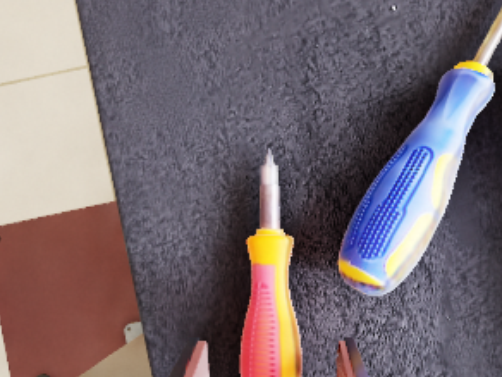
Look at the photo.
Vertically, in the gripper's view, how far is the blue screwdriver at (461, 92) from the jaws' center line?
Up 99 mm

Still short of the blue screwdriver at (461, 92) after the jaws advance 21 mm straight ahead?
Yes

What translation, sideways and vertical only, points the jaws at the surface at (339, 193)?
Right 29 mm, then up 56 mm

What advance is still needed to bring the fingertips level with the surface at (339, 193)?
Approx. 45 mm

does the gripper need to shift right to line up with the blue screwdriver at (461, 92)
Yes

